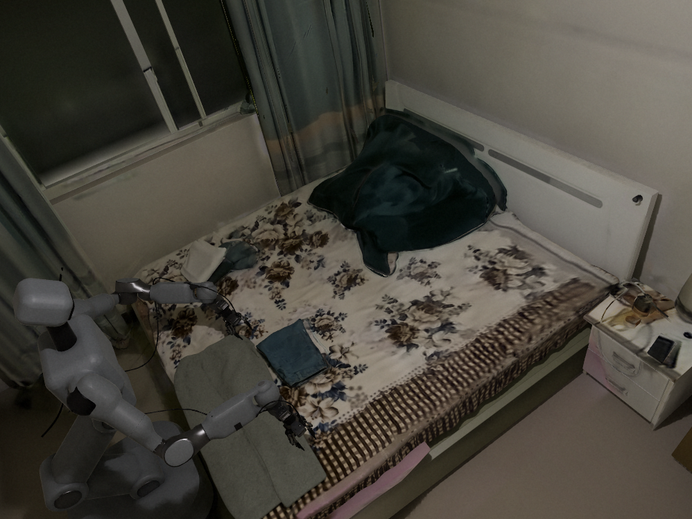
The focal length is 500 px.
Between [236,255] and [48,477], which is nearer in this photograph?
[48,477]

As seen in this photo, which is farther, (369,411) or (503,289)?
(503,289)

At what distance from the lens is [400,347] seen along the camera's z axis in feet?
7.563

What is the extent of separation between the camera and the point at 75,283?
290.0 centimetres

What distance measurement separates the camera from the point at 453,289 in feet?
8.329

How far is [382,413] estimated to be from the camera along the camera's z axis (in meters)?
2.065

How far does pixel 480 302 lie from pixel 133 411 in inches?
63.40

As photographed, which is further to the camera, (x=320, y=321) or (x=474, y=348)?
(x=320, y=321)

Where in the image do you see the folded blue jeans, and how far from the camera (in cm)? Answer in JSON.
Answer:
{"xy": [292, 344], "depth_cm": 237.9}

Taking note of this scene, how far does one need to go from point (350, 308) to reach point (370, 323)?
14.6 cm

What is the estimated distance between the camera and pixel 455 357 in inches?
87.74

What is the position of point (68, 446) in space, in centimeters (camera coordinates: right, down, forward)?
(-111.1, 74.9, 198.2)

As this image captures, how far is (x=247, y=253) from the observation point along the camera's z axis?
113.21 inches

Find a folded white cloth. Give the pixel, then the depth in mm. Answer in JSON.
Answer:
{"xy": [196, 271], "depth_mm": 2803}

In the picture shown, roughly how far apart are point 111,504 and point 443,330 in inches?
67.36

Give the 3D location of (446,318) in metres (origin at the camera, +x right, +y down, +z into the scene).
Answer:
(0.486, 0.286, 2.402)

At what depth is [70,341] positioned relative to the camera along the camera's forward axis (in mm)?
1717

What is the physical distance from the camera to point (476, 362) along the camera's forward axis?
7.208ft

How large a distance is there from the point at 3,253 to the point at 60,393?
1.278 metres
